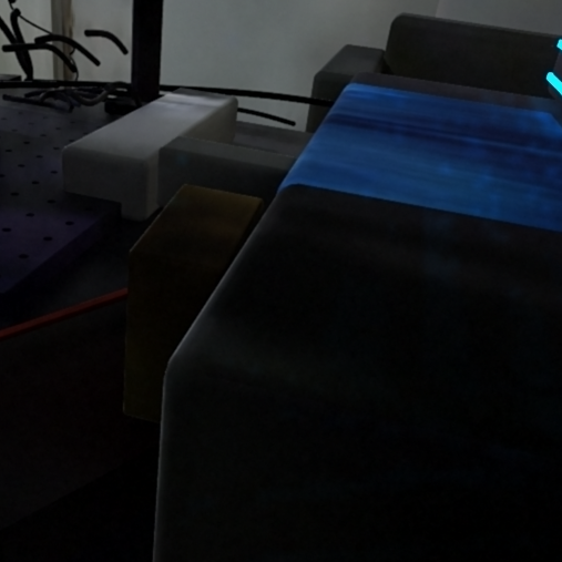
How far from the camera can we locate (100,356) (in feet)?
0.77

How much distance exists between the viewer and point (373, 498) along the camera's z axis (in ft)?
0.35

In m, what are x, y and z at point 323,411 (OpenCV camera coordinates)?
(0.006, 0.021, 0.102)

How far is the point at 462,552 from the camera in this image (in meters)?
0.11

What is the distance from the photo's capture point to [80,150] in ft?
1.33

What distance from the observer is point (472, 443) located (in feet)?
0.33

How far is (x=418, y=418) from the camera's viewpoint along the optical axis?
0.10 metres

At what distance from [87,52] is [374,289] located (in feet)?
1.90

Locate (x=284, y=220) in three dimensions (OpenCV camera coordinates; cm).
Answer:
(0.0, -1.5, 16.7)

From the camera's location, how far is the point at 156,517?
12.3 cm

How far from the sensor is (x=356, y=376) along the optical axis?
10.7 centimetres

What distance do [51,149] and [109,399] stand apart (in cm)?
33.3

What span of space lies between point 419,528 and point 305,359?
0.111 feet

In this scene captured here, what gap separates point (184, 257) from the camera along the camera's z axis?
152 millimetres

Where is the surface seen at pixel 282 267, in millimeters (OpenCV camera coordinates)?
(0, -3, 141)
